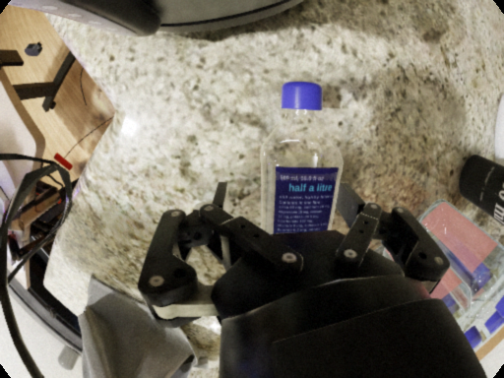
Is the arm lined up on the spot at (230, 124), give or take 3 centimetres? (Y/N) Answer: N
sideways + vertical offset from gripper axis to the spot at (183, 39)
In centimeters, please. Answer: Left by 8.7 centimetres and up by 12.9 centimetres
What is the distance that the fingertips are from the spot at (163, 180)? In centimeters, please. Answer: About 12.1 centimetres
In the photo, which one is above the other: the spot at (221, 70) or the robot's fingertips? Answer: The spot at (221, 70)
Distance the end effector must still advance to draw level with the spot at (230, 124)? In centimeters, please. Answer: About 3.4 centimetres
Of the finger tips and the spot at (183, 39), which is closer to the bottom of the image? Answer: The finger tips
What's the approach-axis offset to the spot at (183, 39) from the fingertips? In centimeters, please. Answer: About 3.9 centimetres
